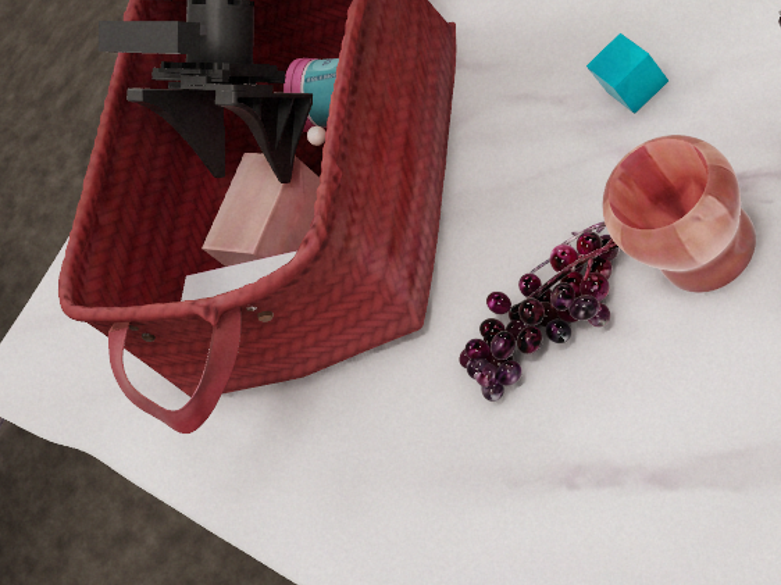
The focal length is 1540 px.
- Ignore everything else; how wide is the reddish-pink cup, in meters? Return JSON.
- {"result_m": 0.12}
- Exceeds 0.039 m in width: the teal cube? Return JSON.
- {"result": true}
